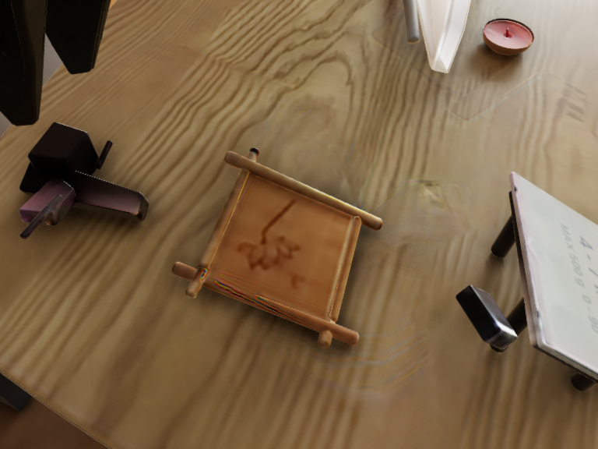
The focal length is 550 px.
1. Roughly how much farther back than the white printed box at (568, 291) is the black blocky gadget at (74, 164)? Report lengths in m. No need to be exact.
0.07 m
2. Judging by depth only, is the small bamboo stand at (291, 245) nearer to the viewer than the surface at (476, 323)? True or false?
false
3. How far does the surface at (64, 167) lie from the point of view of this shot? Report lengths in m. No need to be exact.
0.28 m
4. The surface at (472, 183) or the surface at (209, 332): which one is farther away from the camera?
the surface at (472, 183)
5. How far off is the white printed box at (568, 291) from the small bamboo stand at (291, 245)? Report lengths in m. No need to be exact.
0.12 m
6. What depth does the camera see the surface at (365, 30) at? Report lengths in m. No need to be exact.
0.40 m
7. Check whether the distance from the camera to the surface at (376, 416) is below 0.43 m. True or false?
true
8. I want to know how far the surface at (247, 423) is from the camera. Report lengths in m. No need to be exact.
0.23 m
